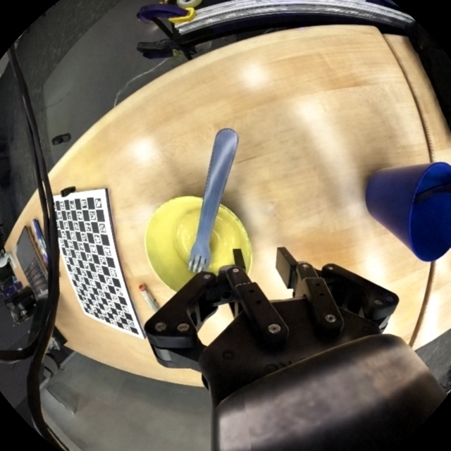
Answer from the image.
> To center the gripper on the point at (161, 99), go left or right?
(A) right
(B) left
B
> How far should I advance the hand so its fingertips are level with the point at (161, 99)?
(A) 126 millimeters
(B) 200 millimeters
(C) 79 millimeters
C
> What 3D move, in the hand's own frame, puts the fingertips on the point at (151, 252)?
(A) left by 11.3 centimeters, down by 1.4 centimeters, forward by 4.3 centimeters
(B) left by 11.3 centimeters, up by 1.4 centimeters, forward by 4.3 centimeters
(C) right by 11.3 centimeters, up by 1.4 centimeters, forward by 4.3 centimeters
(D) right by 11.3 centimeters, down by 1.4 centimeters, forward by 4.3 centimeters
A
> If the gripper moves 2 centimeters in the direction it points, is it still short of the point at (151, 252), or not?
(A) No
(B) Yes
B
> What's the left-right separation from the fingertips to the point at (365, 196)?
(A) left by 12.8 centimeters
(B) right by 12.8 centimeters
B
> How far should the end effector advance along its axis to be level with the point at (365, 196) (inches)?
0.7 inches.
